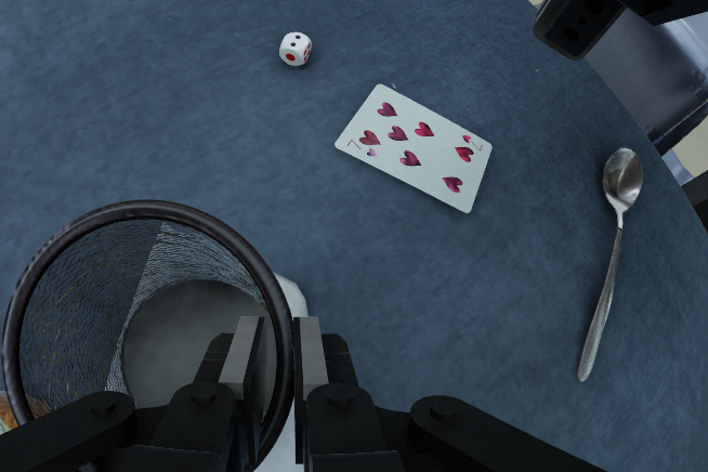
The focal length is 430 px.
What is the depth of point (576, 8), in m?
0.101
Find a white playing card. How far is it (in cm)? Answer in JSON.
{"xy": [406, 139], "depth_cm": 25.4}
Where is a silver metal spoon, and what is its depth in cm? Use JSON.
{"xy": [627, 181], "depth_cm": 24.3}
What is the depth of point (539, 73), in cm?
27.6
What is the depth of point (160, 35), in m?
0.282
